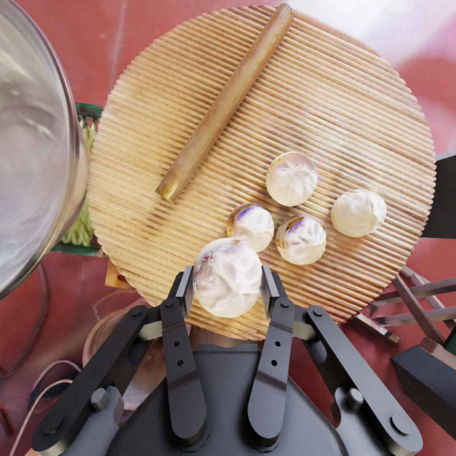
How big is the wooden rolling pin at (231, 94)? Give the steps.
Real size ≈ 30.0 cm
Opposite edges: (163, 197), (290, 7)
Size in pixels = √((290 - 163)² + (197 - 7)²) = 229 px
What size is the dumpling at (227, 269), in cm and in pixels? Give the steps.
Real size ≈ 6.1 cm
Opposite edges: (227, 237), (227, 317)
Size in pixels = 317 - 237 = 80 px
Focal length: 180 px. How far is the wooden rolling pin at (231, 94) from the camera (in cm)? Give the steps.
Distance from the camera = focal length × real size / size in pixels = 180 × 30.0 / 229 = 23.6 cm
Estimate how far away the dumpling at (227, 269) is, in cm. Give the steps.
Distance from the camera = focal length × real size / size in pixels = 180 × 6.1 / 80 = 13.7 cm
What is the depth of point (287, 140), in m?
0.25
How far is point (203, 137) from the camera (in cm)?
21.8
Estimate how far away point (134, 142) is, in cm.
24.2
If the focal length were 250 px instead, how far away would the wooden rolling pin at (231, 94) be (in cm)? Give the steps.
Distance from the camera = focal length × real size / size in pixels = 250 × 30.0 / 229 = 32.8 cm
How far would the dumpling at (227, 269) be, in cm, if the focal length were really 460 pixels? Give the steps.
Distance from the camera = focal length × real size / size in pixels = 460 × 6.1 / 80 = 35.1 cm
